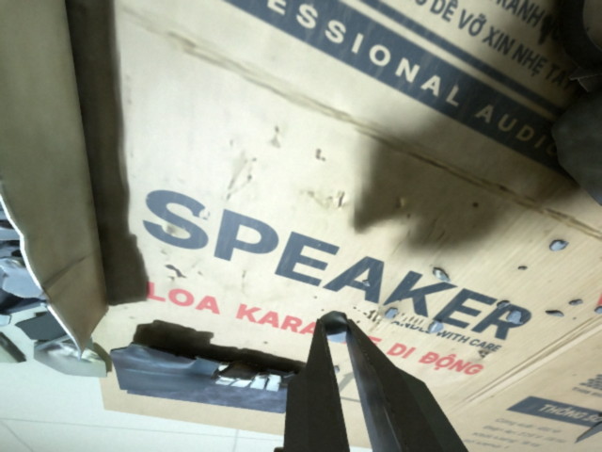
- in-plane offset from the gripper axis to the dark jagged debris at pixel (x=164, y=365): Left by 15.2 cm, down by 11.8 cm.
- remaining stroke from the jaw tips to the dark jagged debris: 8.7 cm.
